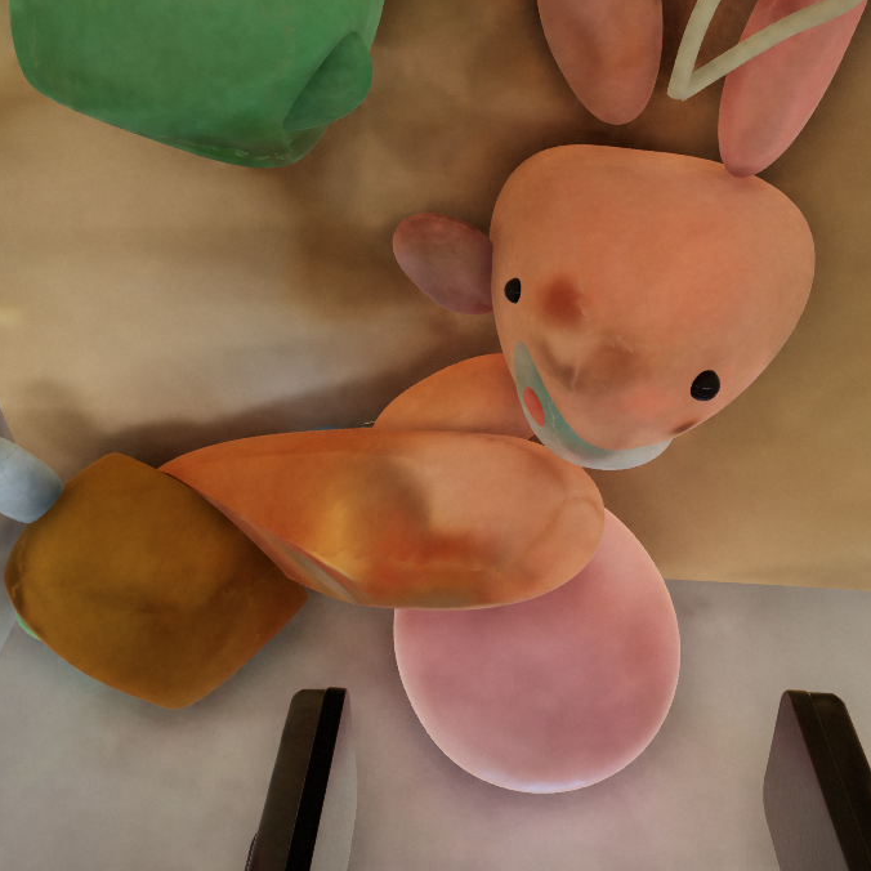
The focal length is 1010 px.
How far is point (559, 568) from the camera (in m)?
0.121
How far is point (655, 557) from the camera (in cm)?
18.9
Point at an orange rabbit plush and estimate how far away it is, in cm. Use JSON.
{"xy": [602, 298], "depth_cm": 9.6}
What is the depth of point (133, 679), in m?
0.144
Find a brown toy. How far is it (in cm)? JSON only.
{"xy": [144, 571], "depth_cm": 14.0}
